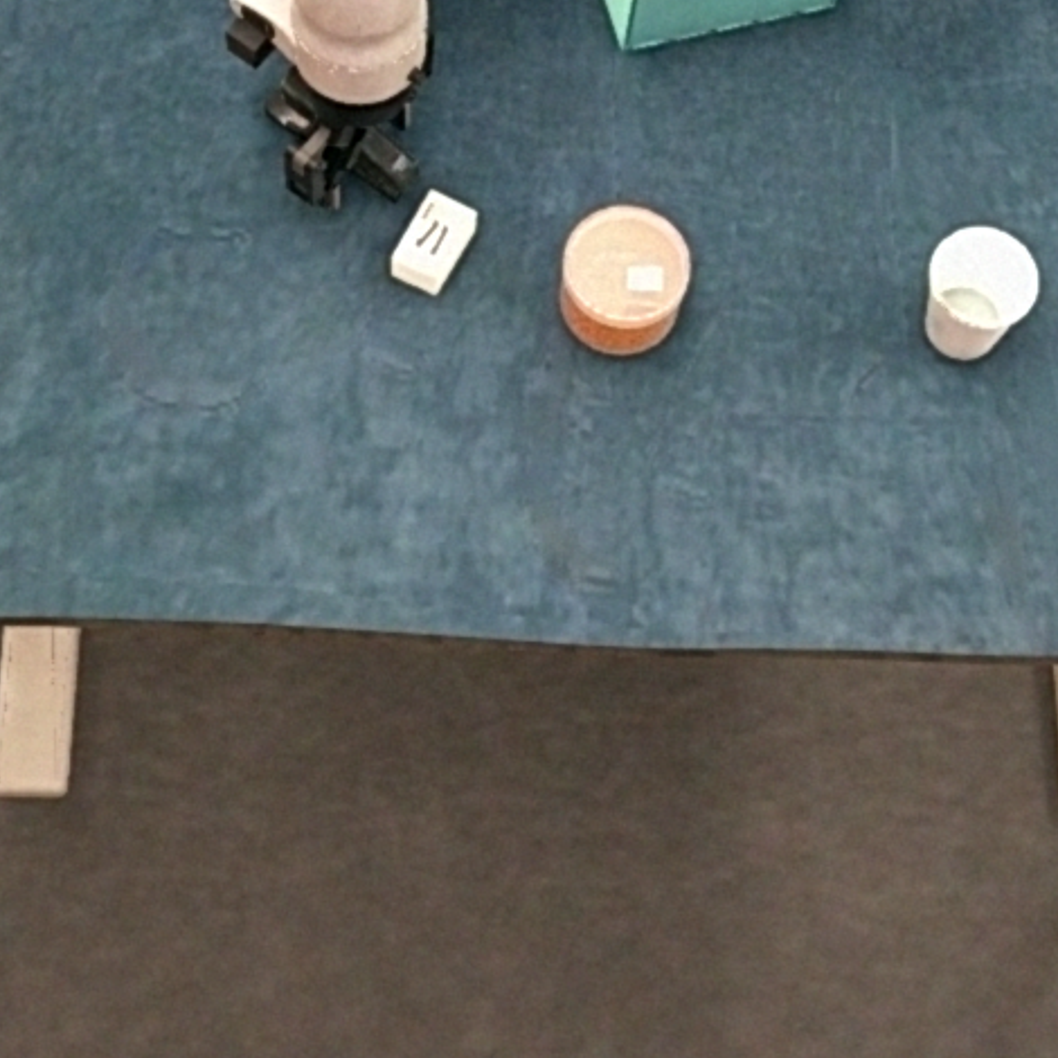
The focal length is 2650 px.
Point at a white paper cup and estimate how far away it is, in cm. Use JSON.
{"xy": [1005, 287], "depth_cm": 185.1}
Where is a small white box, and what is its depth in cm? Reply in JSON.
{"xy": [437, 214], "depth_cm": 186.9}
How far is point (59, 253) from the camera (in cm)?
187.5
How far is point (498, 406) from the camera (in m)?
1.84
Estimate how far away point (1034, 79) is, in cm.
197.1
